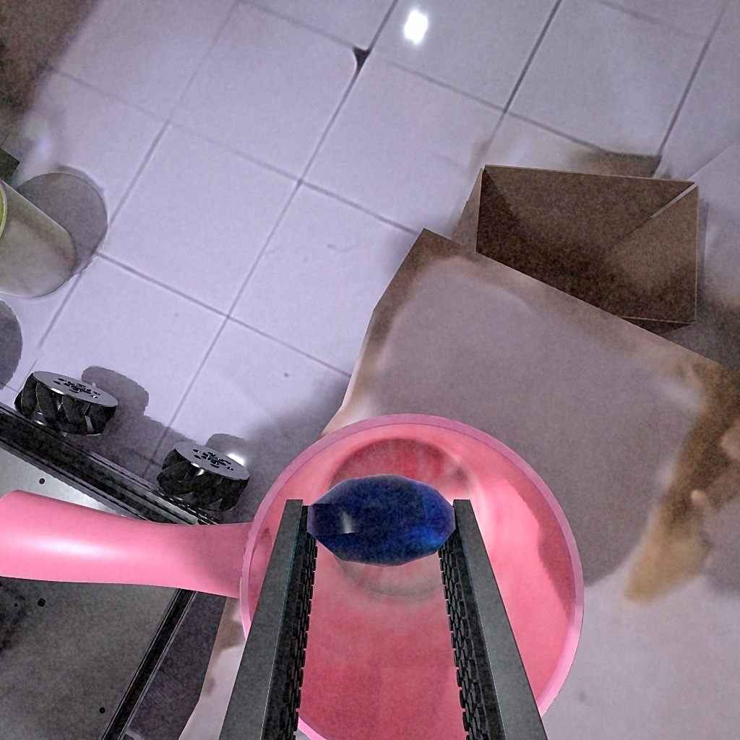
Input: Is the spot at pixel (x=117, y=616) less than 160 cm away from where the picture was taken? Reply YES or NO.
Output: YES.
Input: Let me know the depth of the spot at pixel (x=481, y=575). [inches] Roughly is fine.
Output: 4 in.
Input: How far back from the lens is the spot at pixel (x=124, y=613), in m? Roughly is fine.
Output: 0.68 m.
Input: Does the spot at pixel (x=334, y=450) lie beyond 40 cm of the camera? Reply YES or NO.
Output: NO.
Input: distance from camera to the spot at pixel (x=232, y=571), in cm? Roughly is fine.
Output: 18 cm.
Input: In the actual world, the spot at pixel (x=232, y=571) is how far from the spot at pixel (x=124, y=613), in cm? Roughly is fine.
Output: 68 cm.
